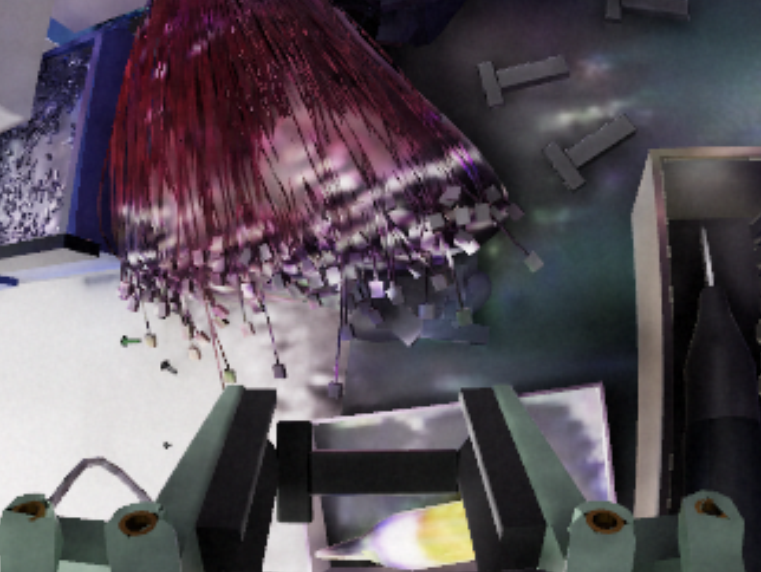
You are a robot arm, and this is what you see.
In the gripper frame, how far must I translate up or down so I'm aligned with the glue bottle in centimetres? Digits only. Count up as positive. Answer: -9.4
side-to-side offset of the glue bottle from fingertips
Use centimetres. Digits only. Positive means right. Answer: +2.5
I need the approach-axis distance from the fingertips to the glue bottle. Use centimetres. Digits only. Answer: 6.4
